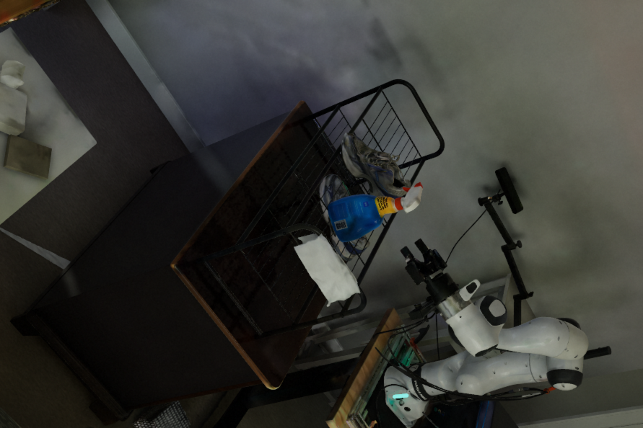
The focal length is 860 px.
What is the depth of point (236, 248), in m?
2.254
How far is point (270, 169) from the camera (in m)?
2.709
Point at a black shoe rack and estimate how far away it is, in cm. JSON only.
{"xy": [359, 308], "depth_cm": 224.0}
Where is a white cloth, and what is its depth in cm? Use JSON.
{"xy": [324, 256], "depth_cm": 214.9}
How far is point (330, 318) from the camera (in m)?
2.298
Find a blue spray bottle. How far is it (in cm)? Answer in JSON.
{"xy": [360, 216], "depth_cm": 230.8}
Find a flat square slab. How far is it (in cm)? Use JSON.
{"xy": [28, 158], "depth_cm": 209.9}
